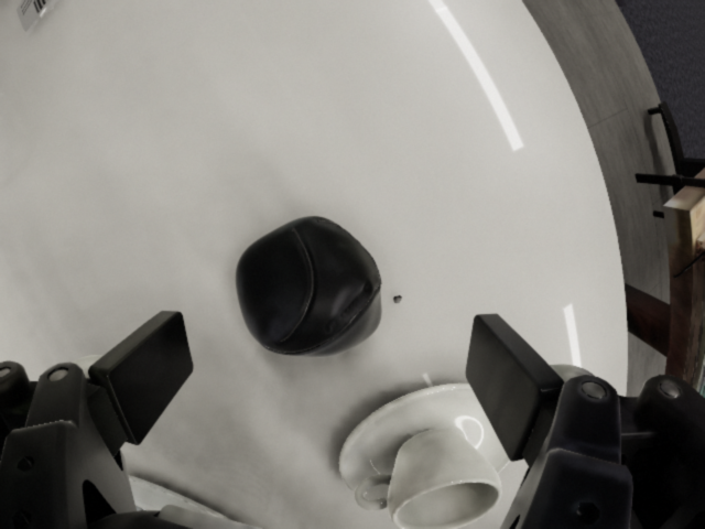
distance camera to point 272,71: 12.4 centimeters
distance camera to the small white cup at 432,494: 16.0 centimeters
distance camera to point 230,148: 13.3 centimeters
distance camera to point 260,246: 11.1 centimeters
